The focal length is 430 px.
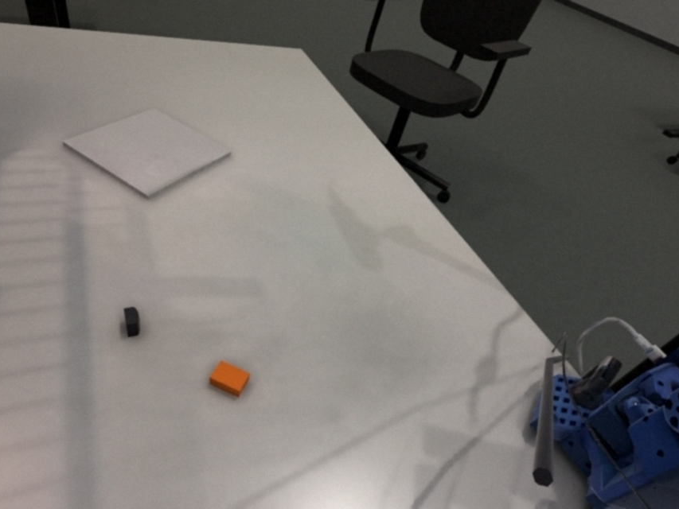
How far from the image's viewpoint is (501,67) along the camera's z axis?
1552mm

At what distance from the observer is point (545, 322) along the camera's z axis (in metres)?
1.580

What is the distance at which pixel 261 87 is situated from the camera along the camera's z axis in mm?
699

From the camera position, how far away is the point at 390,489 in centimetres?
28.8

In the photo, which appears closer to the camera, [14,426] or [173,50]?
[14,426]

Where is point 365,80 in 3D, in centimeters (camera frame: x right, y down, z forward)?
(9.9, -67.3, 166.5)

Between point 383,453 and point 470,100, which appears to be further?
point 470,100

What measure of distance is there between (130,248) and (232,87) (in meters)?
0.394

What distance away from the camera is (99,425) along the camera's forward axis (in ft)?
0.879

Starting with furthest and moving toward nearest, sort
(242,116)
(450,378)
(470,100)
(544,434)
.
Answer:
(470,100)
(242,116)
(450,378)
(544,434)

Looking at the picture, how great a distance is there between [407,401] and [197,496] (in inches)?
6.57

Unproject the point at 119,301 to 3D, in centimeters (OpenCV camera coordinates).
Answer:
(-17.9, 3.8, 33.9)

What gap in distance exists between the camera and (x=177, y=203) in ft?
1.450

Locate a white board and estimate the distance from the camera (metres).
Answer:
(149, 157), 0.478 metres

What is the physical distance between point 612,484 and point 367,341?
187 millimetres

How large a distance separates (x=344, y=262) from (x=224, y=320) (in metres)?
0.142

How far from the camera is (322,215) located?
0.487m

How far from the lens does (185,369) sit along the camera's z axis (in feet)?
1.021

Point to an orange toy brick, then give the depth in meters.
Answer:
[233,374], 0.307 meters
